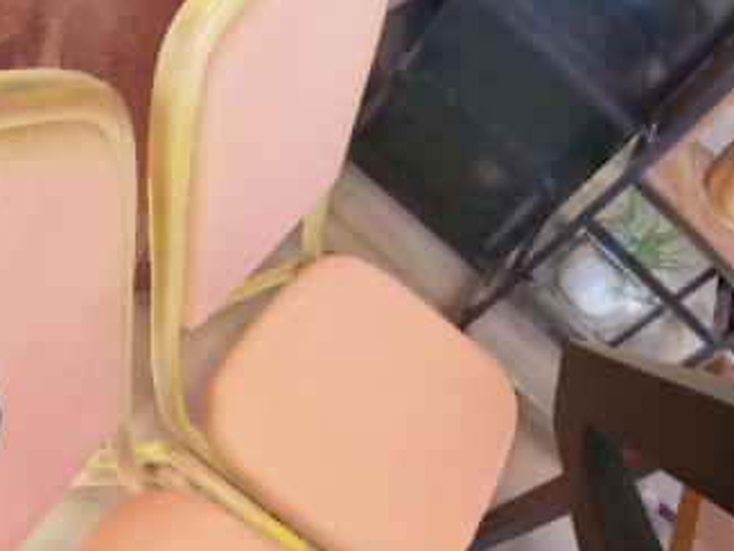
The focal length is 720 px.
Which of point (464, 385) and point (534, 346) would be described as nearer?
point (464, 385)

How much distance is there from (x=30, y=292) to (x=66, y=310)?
0.051 m

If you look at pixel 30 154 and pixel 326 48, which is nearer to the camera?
pixel 30 154

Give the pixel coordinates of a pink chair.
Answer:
(247, 57)

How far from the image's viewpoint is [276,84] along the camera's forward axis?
0.626m

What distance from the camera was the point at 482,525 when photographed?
43.04 inches

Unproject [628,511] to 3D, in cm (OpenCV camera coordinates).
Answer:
(3.4, 3.1, 8.7)

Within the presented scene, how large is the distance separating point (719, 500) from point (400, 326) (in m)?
0.951

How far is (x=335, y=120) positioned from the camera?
832mm

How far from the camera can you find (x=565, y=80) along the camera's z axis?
1.479 meters

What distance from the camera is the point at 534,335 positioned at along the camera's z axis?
1.860 metres

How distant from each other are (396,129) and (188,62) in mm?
1280

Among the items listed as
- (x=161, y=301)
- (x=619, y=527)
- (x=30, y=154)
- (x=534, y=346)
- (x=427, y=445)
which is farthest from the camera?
(x=534, y=346)

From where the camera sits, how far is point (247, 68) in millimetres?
556

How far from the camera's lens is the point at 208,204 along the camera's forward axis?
2.009ft

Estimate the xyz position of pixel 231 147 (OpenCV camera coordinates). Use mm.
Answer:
(-114, -107, 597)

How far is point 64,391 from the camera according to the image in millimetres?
500

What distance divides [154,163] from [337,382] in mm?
428
